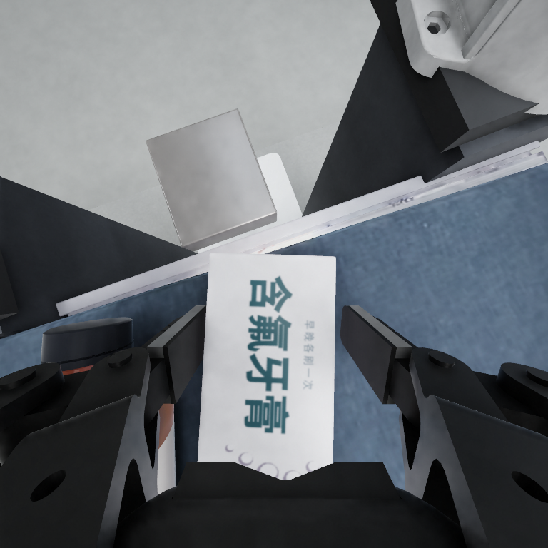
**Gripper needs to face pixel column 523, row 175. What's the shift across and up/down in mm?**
Correction is 182 mm right and 90 mm up.

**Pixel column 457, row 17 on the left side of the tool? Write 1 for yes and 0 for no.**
0

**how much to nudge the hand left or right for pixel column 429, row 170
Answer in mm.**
Just about 138 mm right.

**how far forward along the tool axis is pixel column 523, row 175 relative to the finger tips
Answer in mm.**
50 mm from the fingertips.

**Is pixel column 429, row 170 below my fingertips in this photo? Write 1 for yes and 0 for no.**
0.

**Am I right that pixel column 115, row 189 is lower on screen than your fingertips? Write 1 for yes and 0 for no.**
0.

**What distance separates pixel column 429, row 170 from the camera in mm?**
Close to 150 mm.

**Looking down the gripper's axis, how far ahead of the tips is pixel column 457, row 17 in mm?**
52 mm ahead.

